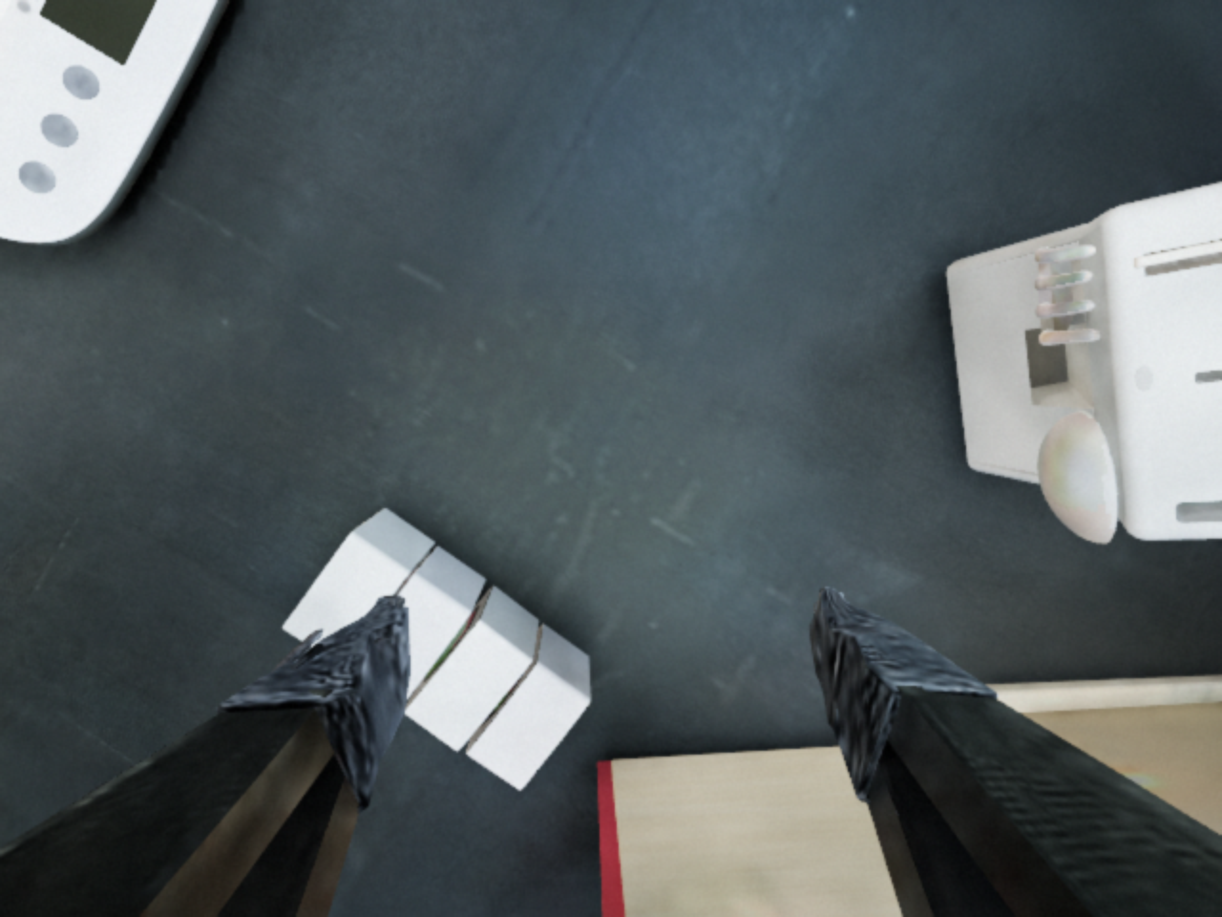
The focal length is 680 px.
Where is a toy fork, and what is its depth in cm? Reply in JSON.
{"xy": [1054, 279], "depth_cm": 14.8}
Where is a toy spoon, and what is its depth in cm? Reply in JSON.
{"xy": [1075, 436], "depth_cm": 14.9}
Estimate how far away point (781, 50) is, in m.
0.226
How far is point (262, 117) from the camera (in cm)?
22.0
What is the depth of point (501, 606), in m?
0.228
